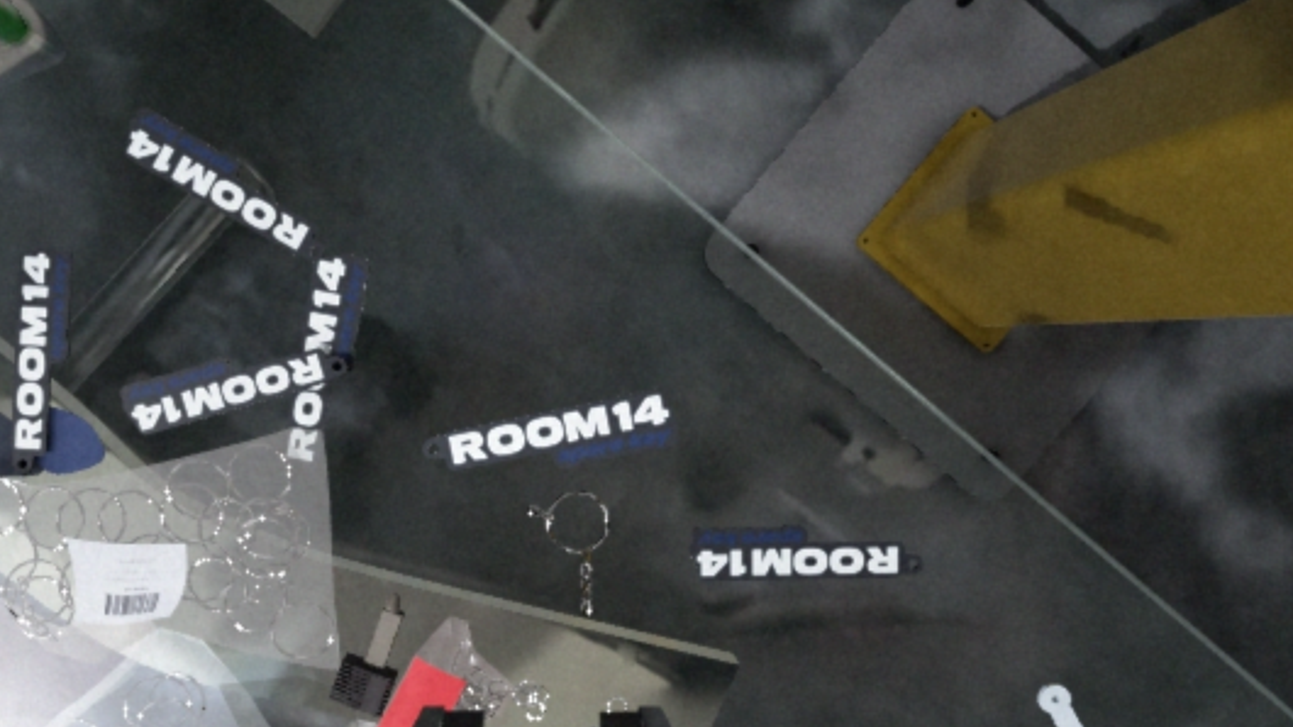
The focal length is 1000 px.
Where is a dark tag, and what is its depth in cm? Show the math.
Pixel: (191, 167)
Opposite edges: (129, 128), (314, 235)
Size in pixels = sqrt((314 - 129)^2 + (235 - 128)^2) = 214 px
True size ≈ 8.2 cm
Distance from the camera = focal length * true size / size in pixels = 1000 * 8.2 / 214 = 38.3 cm
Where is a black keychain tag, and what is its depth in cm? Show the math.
Pixel: (503, 440)
Opposite edges: (446, 461), (672, 416)
Size in pixels = sqrt((672 - 446)^2 + (461 - 416)^2) = 230 px
True size ≈ 9.0 cm
Distance from the camera = focal length * true size / size in pixels = 1000 * 9.0 / 230 = 39.1 cm
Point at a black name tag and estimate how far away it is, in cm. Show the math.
Pixel: (167, 406)
Opposite edges: (126, 412), (324, 355)
Size in pixels = sqrt((324 - 126)^2 + (412 - 355)^2) = 206 px
True size ≈ 8.2 cm
Distance from the camera = focal length * true size / size in pixels = 1000 * 8.2 / 206 = 39.8 cm
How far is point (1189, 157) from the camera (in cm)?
58.7
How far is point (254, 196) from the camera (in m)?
0.387
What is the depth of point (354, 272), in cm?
38.9
